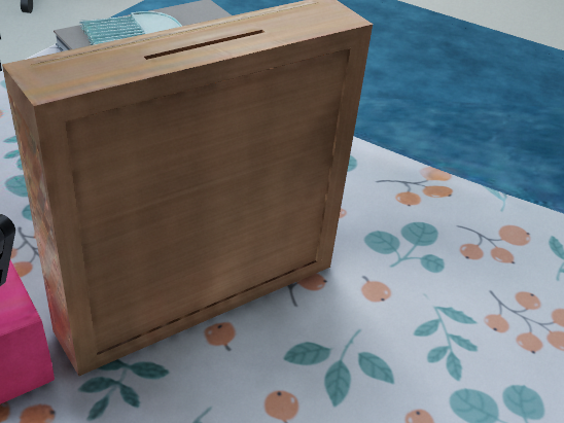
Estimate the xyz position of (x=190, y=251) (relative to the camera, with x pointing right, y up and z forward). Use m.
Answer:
(-0.063, -0.028, 0.500)

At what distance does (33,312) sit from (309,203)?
0.686ft

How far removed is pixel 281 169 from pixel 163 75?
13.1 cm

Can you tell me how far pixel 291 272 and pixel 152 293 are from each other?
4.93 inches

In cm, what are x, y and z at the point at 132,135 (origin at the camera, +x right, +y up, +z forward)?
(-8.5, 4.3, 41.4)

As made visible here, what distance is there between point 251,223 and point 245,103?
0.340 feet

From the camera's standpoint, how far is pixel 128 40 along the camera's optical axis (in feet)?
1.40

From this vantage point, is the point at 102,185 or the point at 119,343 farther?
the point at 119,343

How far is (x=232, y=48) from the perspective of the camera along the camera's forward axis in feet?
1.41

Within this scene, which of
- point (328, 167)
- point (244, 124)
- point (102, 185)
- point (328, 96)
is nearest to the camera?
point (102, 185)

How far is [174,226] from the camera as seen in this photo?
0.48 m

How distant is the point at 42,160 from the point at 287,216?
8.01 inches

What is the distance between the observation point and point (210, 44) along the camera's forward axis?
1.428ft

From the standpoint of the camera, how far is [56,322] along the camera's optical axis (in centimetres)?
51.1

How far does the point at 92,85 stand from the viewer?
0.39 meters

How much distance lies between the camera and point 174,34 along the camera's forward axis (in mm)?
437

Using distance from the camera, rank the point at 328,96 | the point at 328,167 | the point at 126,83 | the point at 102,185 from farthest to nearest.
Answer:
1. the point at 328,167
2. the point at 328,96
3. the point at 102,185
4. the point at 126,83

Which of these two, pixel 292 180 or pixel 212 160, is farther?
pixel 292 180

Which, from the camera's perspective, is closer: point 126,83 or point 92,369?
point 126,83

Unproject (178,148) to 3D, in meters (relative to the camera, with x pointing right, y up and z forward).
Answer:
(-0.062, 0.038, 0.440)

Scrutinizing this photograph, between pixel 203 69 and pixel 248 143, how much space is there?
72 millimetres

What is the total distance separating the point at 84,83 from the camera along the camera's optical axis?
1.266ft

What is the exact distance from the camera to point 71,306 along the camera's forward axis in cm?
46.1
